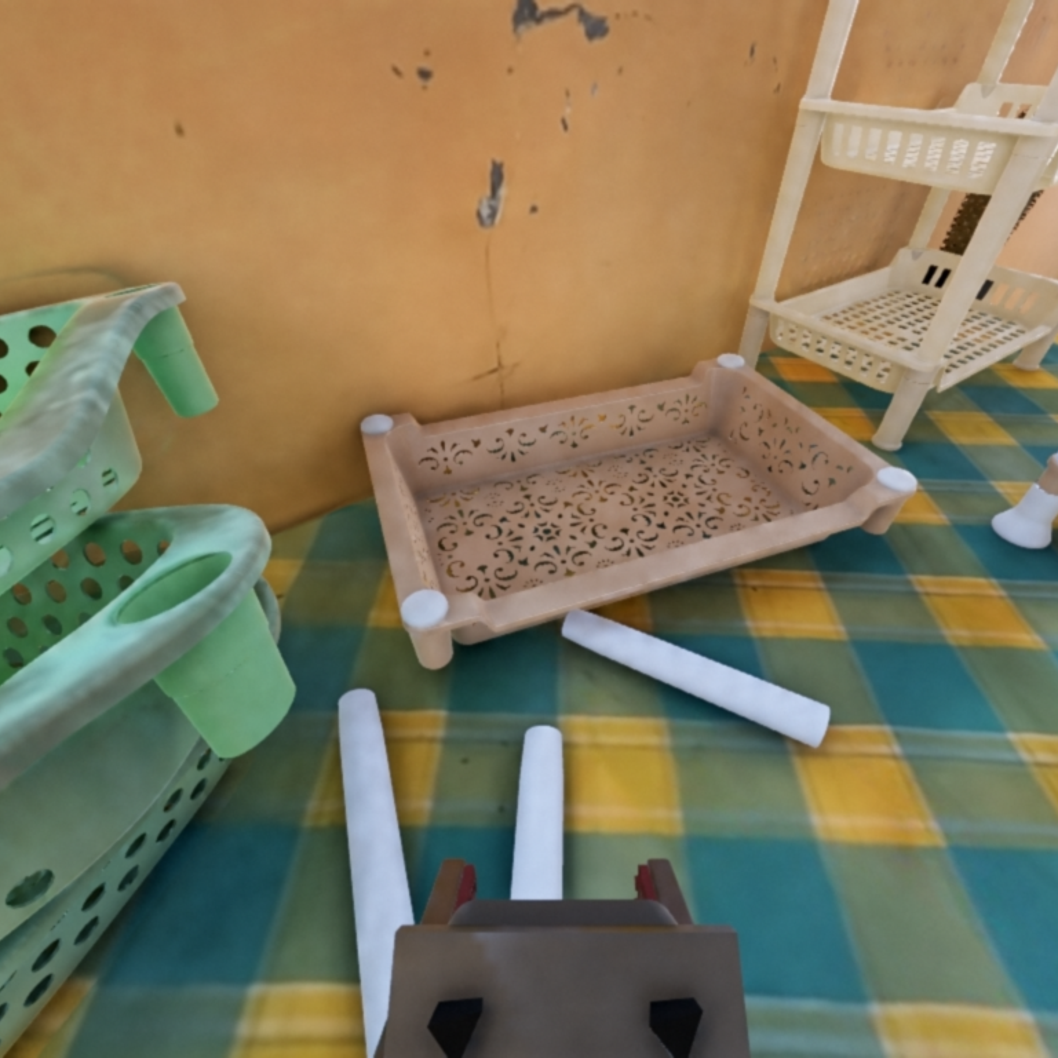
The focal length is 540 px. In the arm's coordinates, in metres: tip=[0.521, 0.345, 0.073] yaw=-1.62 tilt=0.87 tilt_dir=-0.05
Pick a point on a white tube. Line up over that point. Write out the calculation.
White tube: at (543, 805)
Going straight down, the gripper lands at: (554, 955)
Gap right in the picture ≈ -0.004 m
Gap up in the picture ≈ 0.043 m
Picture right, in the arm's axes = (cos(yaw), sin(yaw)) = (cos(-1.62), sin(-1.62)) = (-0.049, -0.999)
Picture up, in the arm's axes = (-sin(yaw), cos(yaw)) = (0.999, -0.049)
Move = gap right × picture right + gap up × picture up = -0.004 × (-0.049, -0.999) + 0.043 × (0.999, -0.049) = (0.043, 0.002) m
New position = tip + move = (0.521, 0.345) + (0.043, 0.002) = (0.564, 0.347) m
Distance to move = √(0.043² + 0.002²) = 0.043 m
Lined up before the move (within 0.02 m)? 0.043 ≥ 0.02, so no
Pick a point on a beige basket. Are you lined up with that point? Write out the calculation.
Beige basket: at (420, 591)
Going straight down, the gripper lands at: (554, 955)
Gap right in the picture ≈ -0.056 m
Gap up in the picture ≈ 0.114 m
Picture right, in the arm's axes = (cos(yaw), sin(yaw)) = (cos(-1.62), sin(-1.62)) = (-0.049, -0.999)
Picture up, in the arm's axes = (-sin(yaw), cos(yaw)) = (0.999, -0.049)
Move = gap right × picture right + gap up × picture up = -0.056 × (-0.049, -0.999) + 0.114 × (0.999, -0.049) = (0.117, 0.050) m
New position = tip + move = (0.521, 0.345) + (0.117, 0.050) = (0.638, 0.395) m
Distance to move = √(0.117² + 0.050²) = 0.127 m
Lined up (within 0.02 m)? 0.127 ≥ 0.02, so no
